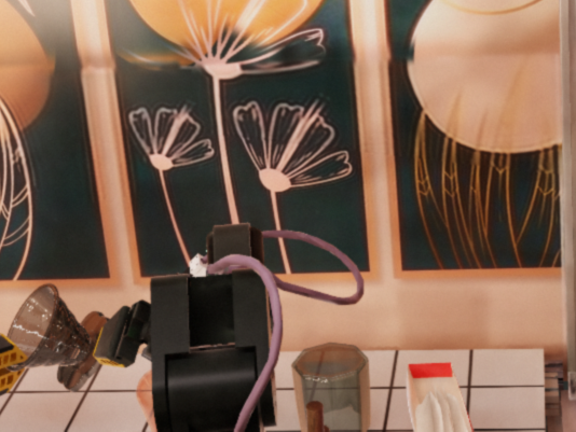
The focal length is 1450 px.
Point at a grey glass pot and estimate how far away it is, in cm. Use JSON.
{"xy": [346, 378], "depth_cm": 170.0}
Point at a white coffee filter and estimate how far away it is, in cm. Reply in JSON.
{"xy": [432, 418], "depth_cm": 163.8}
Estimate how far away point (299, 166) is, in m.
1.87
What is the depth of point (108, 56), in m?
1.84
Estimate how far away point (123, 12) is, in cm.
181.9
